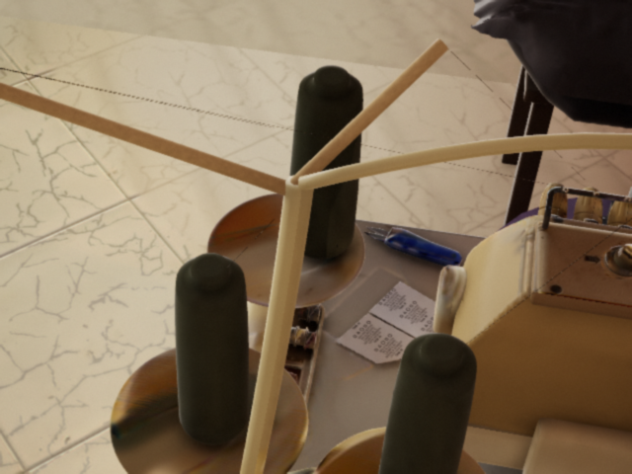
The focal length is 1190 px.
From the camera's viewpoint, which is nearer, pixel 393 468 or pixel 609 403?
pixel 393 468

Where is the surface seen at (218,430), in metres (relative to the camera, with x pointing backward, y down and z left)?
(-0.811, 0.132, 0.066)

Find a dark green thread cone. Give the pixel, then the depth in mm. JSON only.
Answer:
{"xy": [209, 302], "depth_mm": 720}

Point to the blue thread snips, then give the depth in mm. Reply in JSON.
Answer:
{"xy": [426, 248], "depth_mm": 1241}

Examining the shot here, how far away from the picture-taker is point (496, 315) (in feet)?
3.21

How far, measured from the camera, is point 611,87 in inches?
70.51

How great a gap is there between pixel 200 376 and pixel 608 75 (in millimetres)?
1198

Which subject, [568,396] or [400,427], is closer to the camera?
[400,427]

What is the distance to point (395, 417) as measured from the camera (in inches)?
28.50

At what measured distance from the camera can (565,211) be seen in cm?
105.3

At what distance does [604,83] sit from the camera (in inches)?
70.57

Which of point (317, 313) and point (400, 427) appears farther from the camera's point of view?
point (317, 313)

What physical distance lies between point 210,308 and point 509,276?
1.171 feet

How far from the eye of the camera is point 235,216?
3.195 feet

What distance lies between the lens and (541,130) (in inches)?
80.38

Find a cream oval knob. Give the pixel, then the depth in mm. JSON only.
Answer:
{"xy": [443, 313], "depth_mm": 1052}

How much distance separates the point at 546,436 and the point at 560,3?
1040 mm

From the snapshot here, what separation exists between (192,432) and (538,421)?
1.198ft

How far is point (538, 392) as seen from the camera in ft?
3.35

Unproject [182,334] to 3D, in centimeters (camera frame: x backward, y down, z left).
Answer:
(-74.8, 6.1, 8.4)

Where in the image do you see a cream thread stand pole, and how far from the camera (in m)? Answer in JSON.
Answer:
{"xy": [282, 315], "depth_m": 0.665}
